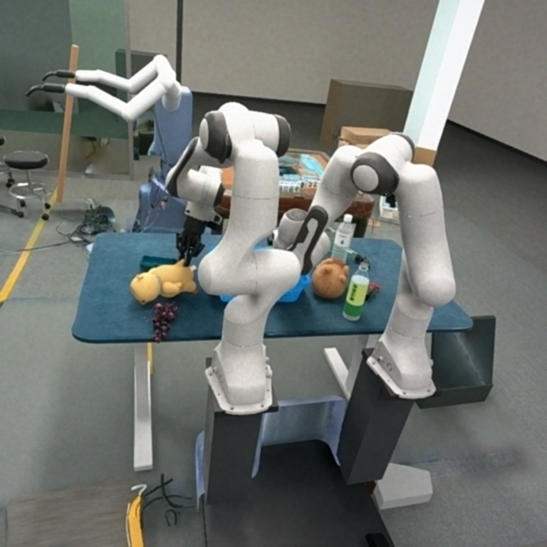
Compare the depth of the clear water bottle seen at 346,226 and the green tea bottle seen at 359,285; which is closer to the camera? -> the green tea bottle
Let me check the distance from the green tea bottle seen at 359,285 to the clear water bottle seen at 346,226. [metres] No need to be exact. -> ~0.4m
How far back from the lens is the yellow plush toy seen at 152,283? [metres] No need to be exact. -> 1.5m or so.
